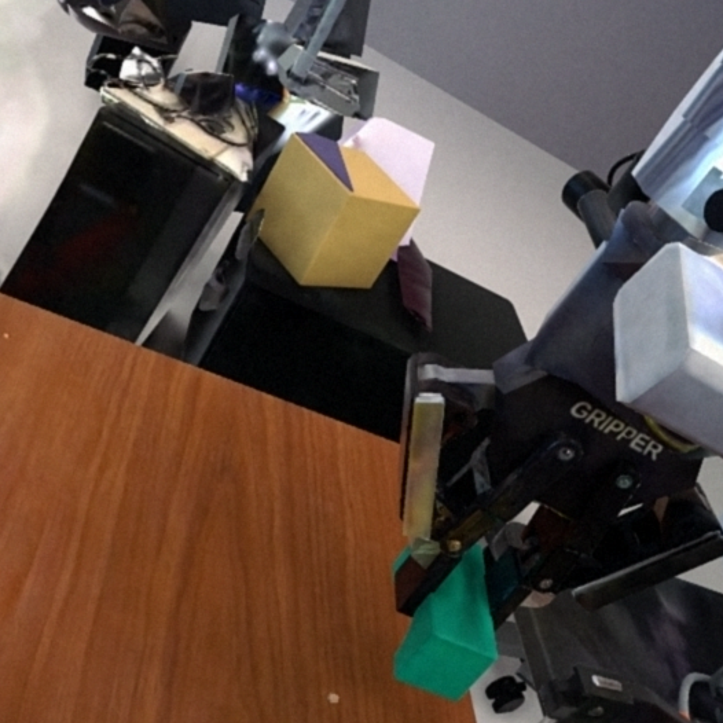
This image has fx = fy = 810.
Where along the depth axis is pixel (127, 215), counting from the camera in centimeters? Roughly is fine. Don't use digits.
One hundred thirty-two centimetres.
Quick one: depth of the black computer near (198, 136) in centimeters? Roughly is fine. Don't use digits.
One hundred thirty-three centimetres.
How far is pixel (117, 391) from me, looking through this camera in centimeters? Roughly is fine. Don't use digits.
Forty-one centimetres.
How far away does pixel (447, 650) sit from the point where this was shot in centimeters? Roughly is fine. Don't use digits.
Thirty centimetres.
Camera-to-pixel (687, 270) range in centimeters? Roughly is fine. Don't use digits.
Seventeen centimetres.
